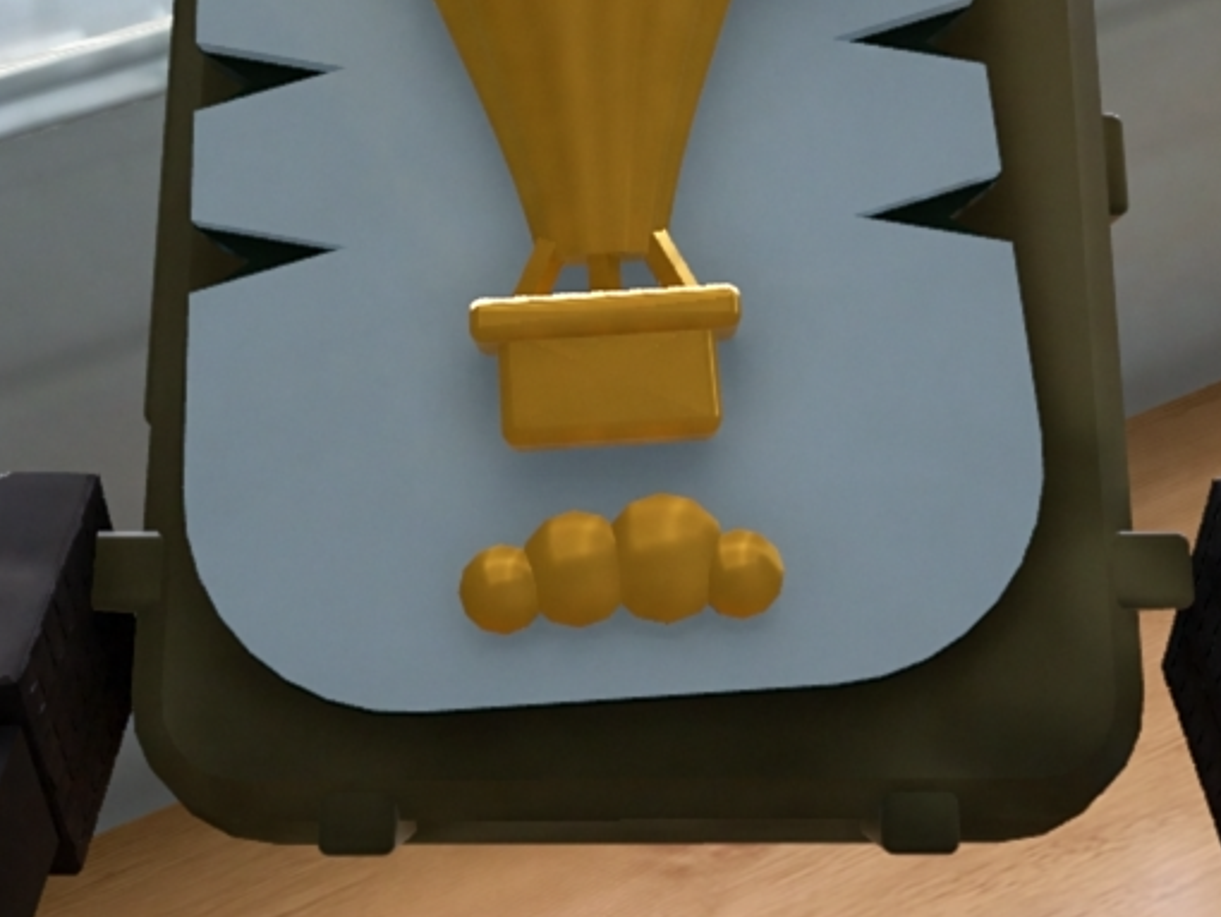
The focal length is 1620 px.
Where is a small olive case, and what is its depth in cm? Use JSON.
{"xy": [511, 164], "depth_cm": 10.1}
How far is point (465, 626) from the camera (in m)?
0.096
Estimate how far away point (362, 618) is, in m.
0.096
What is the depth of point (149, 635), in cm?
10.2
